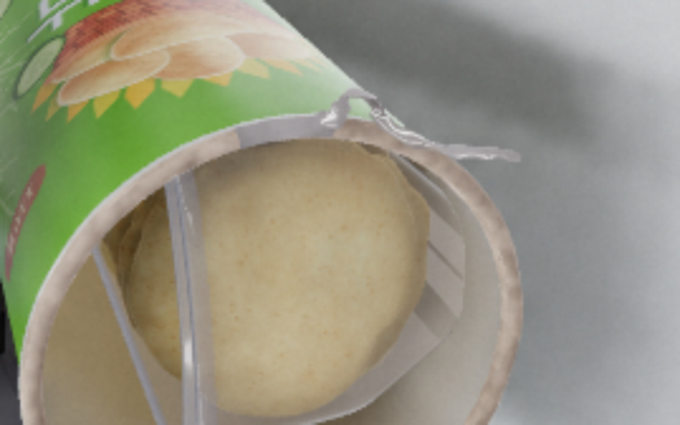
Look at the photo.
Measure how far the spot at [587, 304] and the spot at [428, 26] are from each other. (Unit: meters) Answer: 0.069 m.
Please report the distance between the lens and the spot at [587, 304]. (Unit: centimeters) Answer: 20.0 cm.
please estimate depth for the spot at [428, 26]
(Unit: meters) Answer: 0.239 m.
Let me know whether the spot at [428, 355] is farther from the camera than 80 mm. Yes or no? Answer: Yes.
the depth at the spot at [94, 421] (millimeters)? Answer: 184 mm.
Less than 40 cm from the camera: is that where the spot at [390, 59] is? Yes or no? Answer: Yes.
